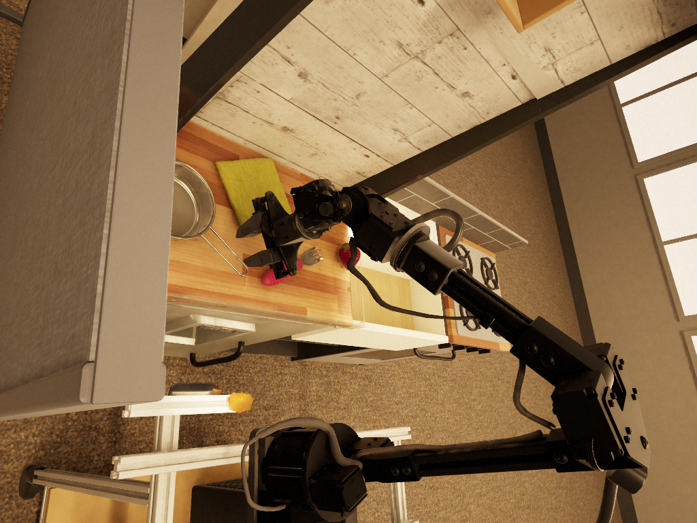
**Question:** What is the distance between pixel (x=362, y=45) and the silver metal pan at (x=196, y=198), measured point to point (centimeters)? Return JSON.
**Answer:** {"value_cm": 27.0}

**Question:** Work out how far pixel (x=274, y=210) is from the camera's viewpoint. Use centimeters. Return JSON.
**Answer:** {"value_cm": 49.4}

**Question:** I'd like the distance from the camera to the silver metal pan at (x=196, y=198). Use centimeters. Return JSON.
**Answer:** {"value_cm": 55.5}

**Question:** Please tell me the depth of pixel (x=20, y=88) as seen from the camera. Use centimeters. Return JSON.
**Answer:** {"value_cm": 73.6}

**Question:** Camera-to-pixel (x=465, y=364) range (centimeters)? Return JSON.
**Answer:** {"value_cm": 207.6}

**Question:** Report the depth value at pixel (x=362, y=45). Use centimeters. Return JSON.
**Answer:** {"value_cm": 47.8}

**Question:** Estimate depth: pixel (x=133, y=133). Use centimeters. Return JSON.
**Answer:** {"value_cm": 24.8}

